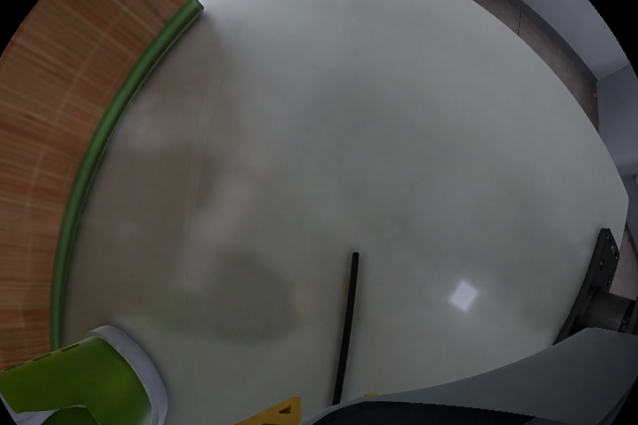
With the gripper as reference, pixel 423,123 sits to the right.
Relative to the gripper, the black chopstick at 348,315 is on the right.
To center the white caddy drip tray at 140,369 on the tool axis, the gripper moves 15.9cm left and 6.0cm down.
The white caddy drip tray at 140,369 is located 17.4cm from the end effector's fingertips.
